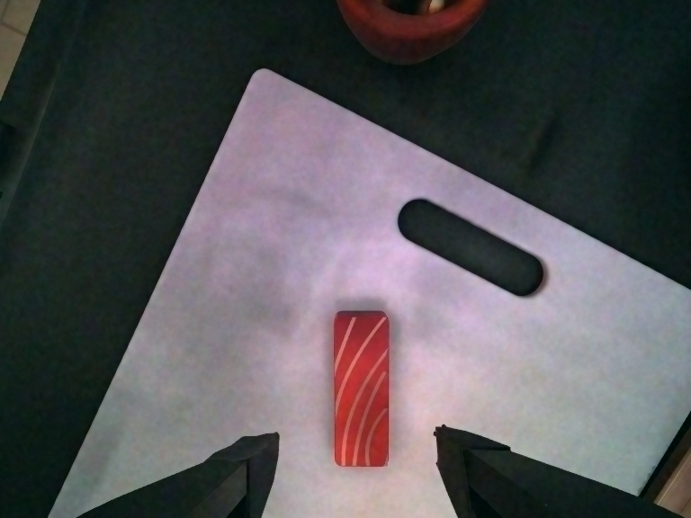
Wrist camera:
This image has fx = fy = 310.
1. The toy salmon slice located at <366, 366> — depth (inches)? Leave out the unit.
5.9
2. Distance from camera to the point at <24, 401>: does it exceed 5 in?
yes
3. Tell me if the point at <288, 366> is beyond 4 in from the camera.
yes
4. Taking depth into account, what's the distance between the toy salmon slice located at <366, 366> and the point at <659, 415> (inches)? Leave out the unit.
6.1
5. Length of the straight line joining the point at <150, 85> and the point at <141, 245> (inches)? Leave out the unit.
3.2
6. How far from the camera would you say the point at <160, 444> is (inches)? Leave out the unit.
6.5
